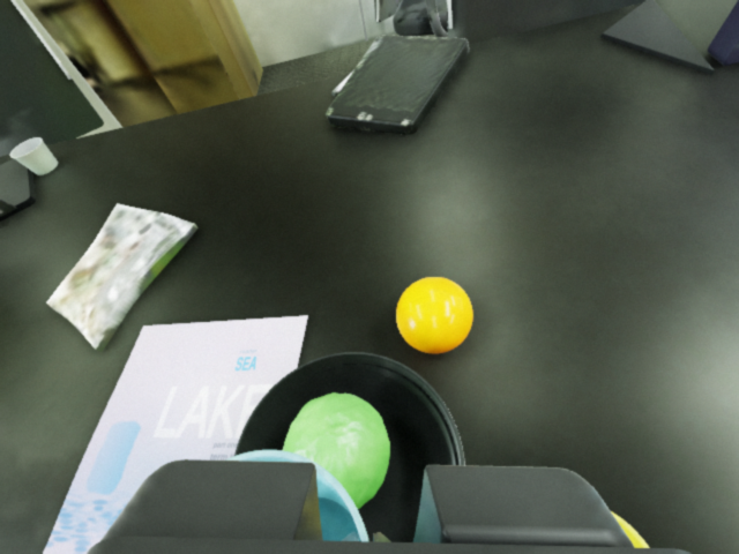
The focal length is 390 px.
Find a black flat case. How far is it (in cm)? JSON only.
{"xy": [413, 79], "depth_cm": 69.5}
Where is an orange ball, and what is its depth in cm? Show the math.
Location: (427, 311)
Opposite edges: (396, 315), (473, 315)
Size in pixels = 473 − 396 = 77 px
Physical size ≈ 7.5 cm
Distance from the camera = focal length × physical size / size in pixels = 390 × 7.5 / 77 = 38.0 cm
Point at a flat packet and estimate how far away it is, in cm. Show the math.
Location: (156, 242)
Opposite edges: (72, 324), (160, 212)
Size in pixels = √((160 − 72)² + (324 − 212)²) = 142 px
Physical size ≈ 20.4 cm
Distance from the camera = focal length × physical size / size in pixels = 390 × 20.4 / 142 = 56.0 cm
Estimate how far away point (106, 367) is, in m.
0.49
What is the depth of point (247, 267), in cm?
53.8
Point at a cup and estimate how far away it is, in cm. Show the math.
Location: (39, 162)
Opposite edges: (22, 143), (45, 174)
Size in pixels = √((45 − 22)² + (174 − 143)²) = 39 px
Physical size ≈ 7.7 cm
Distance from the camera = focal length × physical size / size in pixels = 390 × 7.7 / 39 = 77.0 cm
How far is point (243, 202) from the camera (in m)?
0.62
